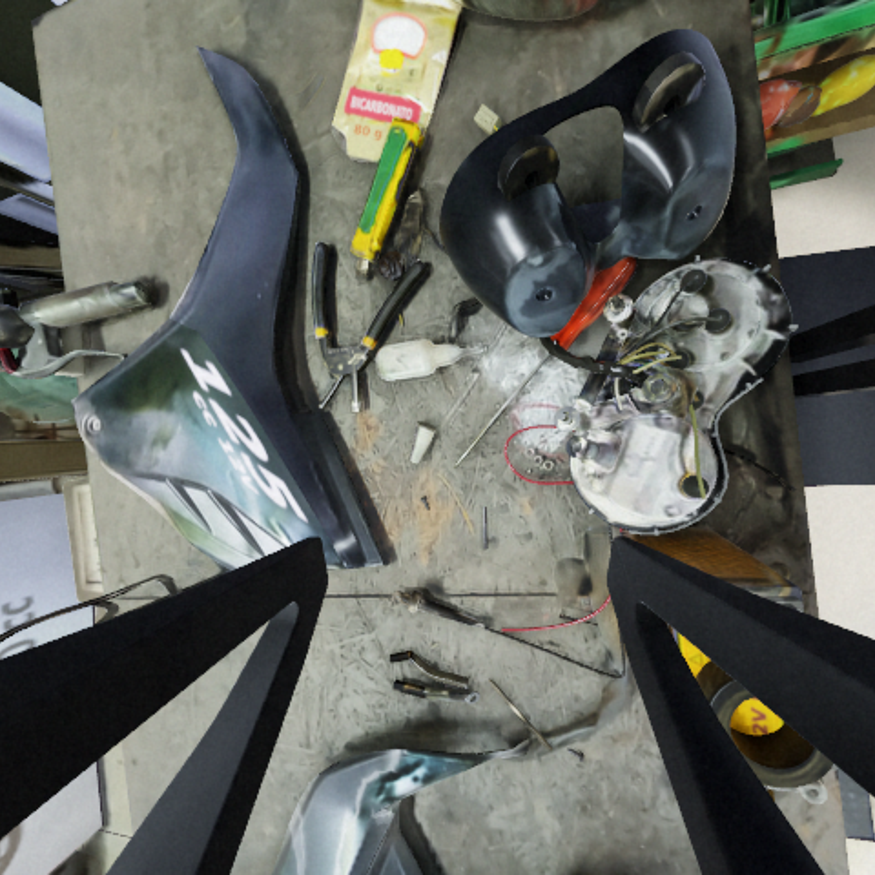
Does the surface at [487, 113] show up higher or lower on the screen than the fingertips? Higher.
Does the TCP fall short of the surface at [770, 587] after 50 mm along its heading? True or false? True.
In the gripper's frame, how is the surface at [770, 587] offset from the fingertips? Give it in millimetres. right 162; down 85; forward 79
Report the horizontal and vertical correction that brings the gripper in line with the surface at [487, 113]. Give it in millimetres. right 16; up 218
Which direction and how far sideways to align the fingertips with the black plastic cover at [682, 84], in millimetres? right 117
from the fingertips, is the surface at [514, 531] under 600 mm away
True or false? True.
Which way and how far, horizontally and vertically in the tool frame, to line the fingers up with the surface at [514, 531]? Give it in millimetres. right 44; down 148
